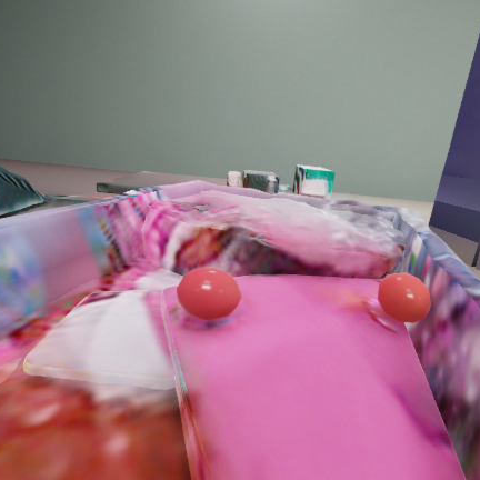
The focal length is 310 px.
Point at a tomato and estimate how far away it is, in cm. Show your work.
Position in the image: (220, 292)
Edges: (181, 280), (236, 307)
Size in pixels = sqrt((236 - 181)**2 + (307 - 280)**2) = 61 px
True size ~ 2.7 cm
Depth = focal length * true size / size in pixels = 310 * 2.7 / 61 = 13.7 cm
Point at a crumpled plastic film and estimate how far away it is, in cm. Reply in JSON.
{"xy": [368, 249], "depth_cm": 21.7}
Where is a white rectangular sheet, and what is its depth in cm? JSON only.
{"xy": [105, 346], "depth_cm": 14.3}
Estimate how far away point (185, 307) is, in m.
0.134
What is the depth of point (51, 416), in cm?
11.6
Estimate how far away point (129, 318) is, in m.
0.163
